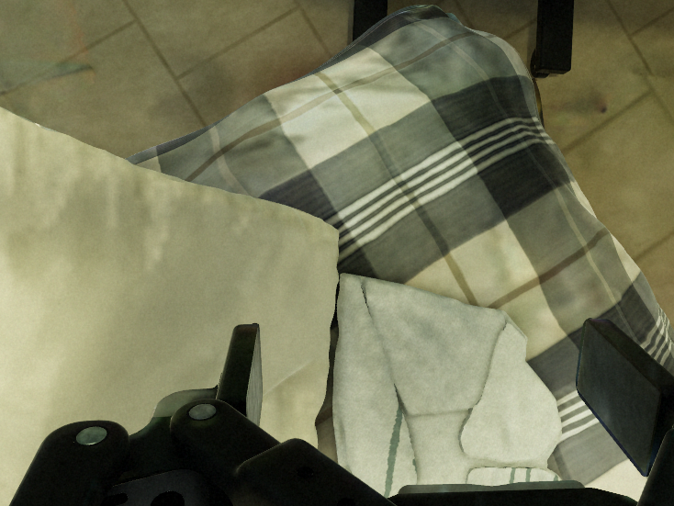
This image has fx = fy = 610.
What depth would a depth sensor at the camera report for pixel (302, 27)? Report lengths in cm. Format: JSON Answer: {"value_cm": 135}
If you measured from the camera, would pixel (231, 379) or pixel (353, 188) be closer? Format: JSON Answer: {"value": "pixel (231, 379)"}
How far away does pixel (115, 108) sit from the point where this was shot? Report lengths in cm. Format: JSON Answer: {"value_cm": 130}
Looking at this photo, what's the depth of pixel (327, 51)? Report lengths in cm. Format: JSON Answer: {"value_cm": 136}
